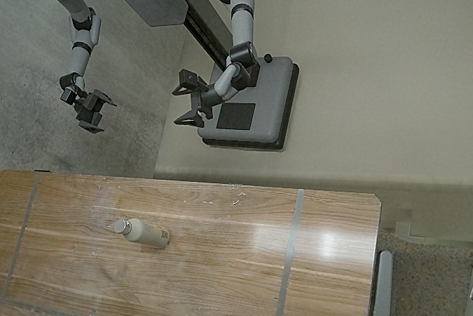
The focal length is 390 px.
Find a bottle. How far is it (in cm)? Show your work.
Location: (140, 229)
Edges: (143, 244), (150, 224)
Size in pixels = sqrt((150 - 143)^2 + (244 - 224)^2) = 21 px
Real size ≈ 6.2 cm
Depth = focal length * real size / size in pixels = 390 * 6.2 / 21 = 115.1 cm
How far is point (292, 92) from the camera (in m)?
2.066
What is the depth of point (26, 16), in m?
1.599
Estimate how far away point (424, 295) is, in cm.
168.5
